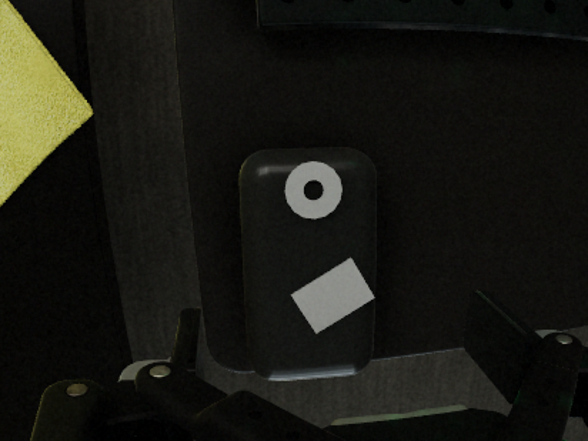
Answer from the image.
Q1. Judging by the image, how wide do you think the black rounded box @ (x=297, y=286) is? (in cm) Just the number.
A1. 5.5

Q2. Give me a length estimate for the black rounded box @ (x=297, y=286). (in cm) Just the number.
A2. 9.6

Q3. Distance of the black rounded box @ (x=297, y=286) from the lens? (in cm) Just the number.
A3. 20.1

